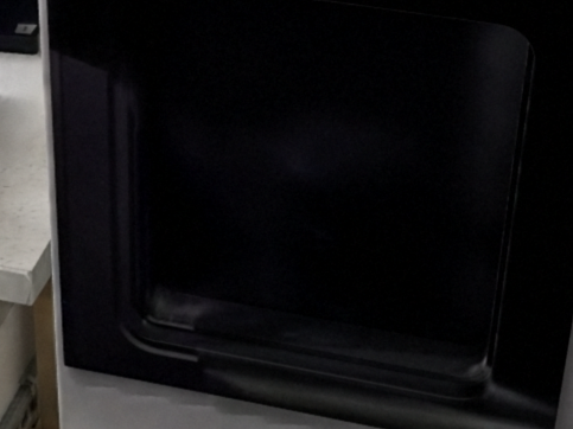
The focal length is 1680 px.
Is point column 424, row 330 out past 60 cm from the camera? Yes or no?
yes
I want to know how far point column 312, row 275 is from the camera. (in cm) Round it.
94
Any idea how far point column 424, row 330 is from point column 368, row 164? (in cm) Round it.
11
What is the distance between the camera and point column 399, row 257? (in cm) Round it.
92
